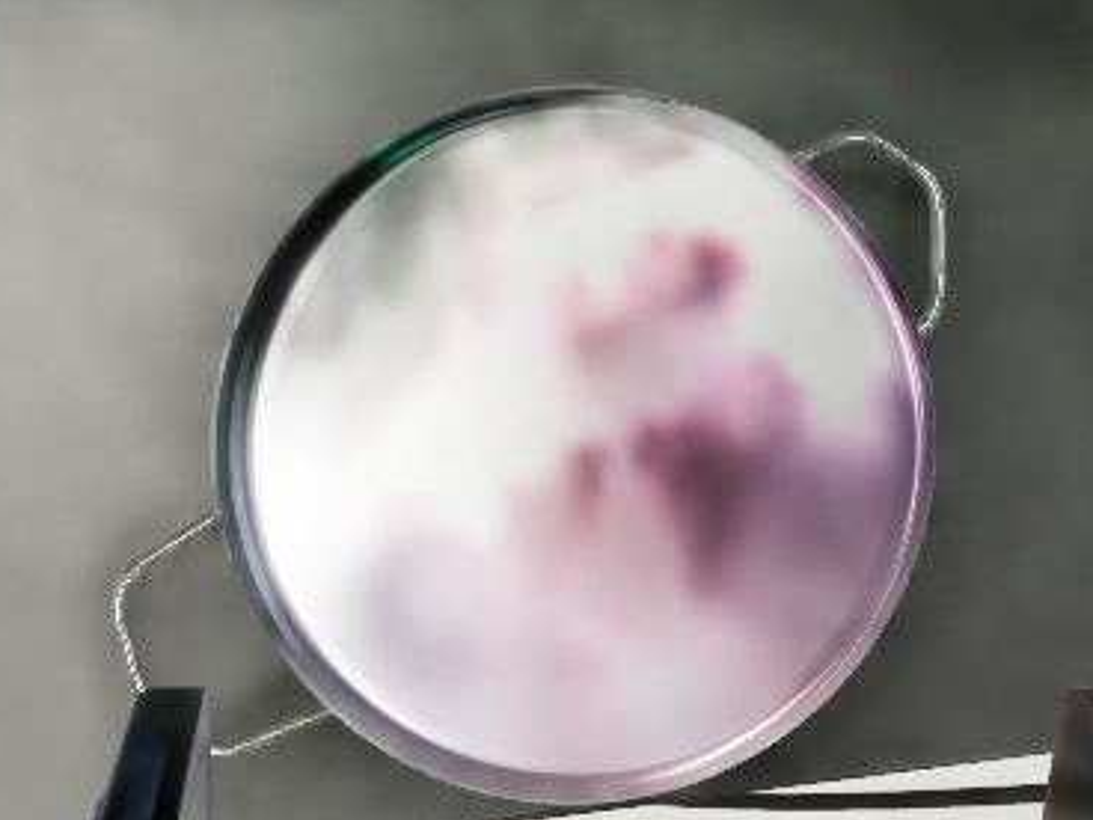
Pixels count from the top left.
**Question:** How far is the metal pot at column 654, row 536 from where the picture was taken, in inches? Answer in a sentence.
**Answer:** Looking through the camera, the metal pot at column 654, row 536 is about 7.0 inches away.

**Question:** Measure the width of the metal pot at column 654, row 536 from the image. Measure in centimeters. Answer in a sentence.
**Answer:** Measured across, the metal pot at column 654, row 536 comes to 8.4 centimeters.

